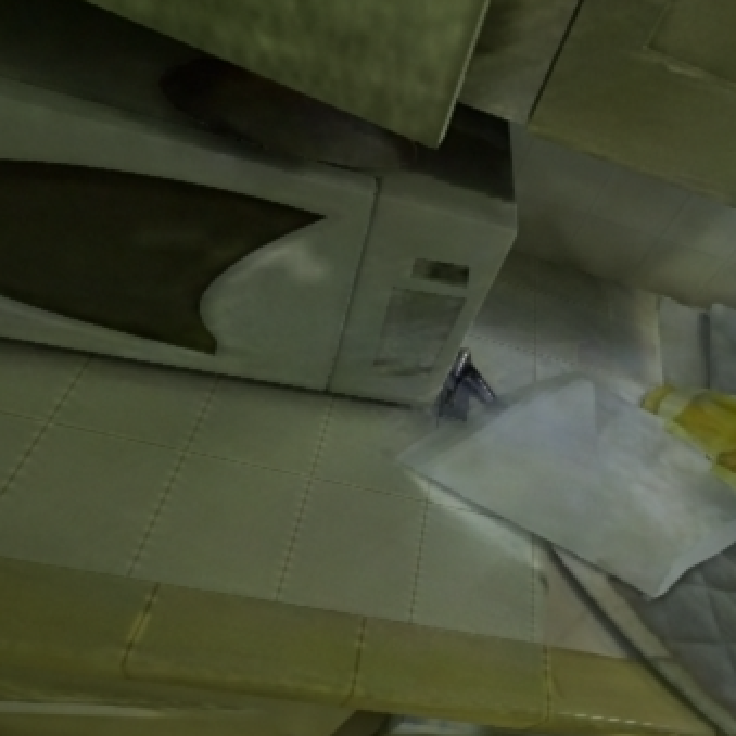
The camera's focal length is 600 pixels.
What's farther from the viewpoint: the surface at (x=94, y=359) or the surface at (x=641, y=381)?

surface at (x=641, y=381)

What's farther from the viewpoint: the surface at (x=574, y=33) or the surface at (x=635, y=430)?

surface at (x=635, y=430)

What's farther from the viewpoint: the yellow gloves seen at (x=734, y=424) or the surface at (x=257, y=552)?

yellow gloves seen at (x=734, y=424)

